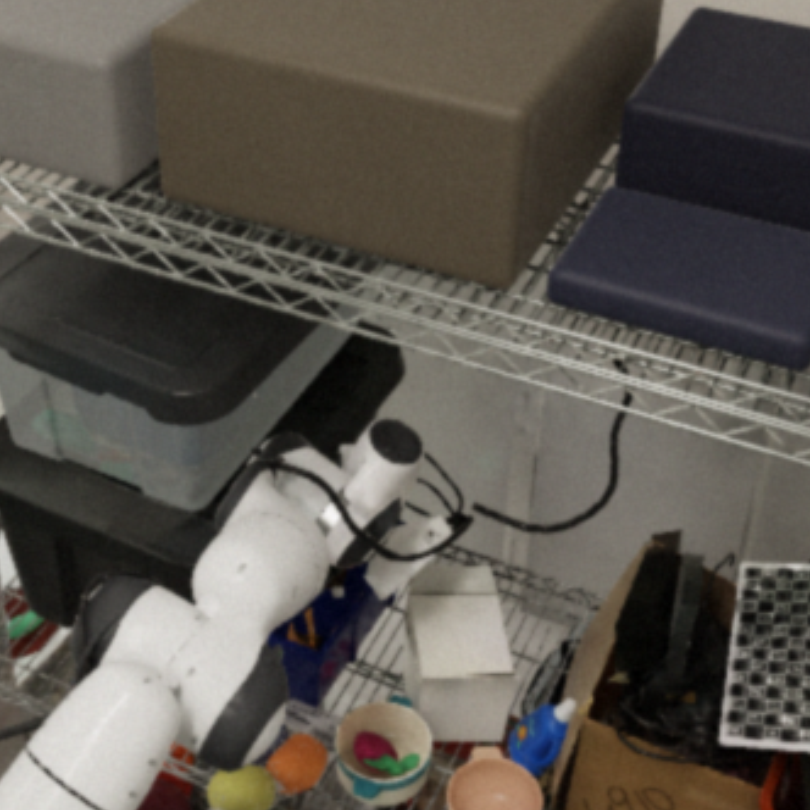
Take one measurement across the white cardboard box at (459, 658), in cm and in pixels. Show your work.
True size ~ 22.9 cm
Edges: (459, 566), (459, 741)
Apparent size = 741 - 566 = 175 px
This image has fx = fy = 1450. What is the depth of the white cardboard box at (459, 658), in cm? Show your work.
Depth = focal length * true size / apparent size = 1450 * 22.9 / 175 = 189.7 cm
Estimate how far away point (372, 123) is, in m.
1.297
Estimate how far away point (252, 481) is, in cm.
155.8
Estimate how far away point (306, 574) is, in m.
1.416
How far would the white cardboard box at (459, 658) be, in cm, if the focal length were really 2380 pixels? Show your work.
Depth = focal length * true size / apparent size = 2380 * 22.9 / 175 = 311.4 cm
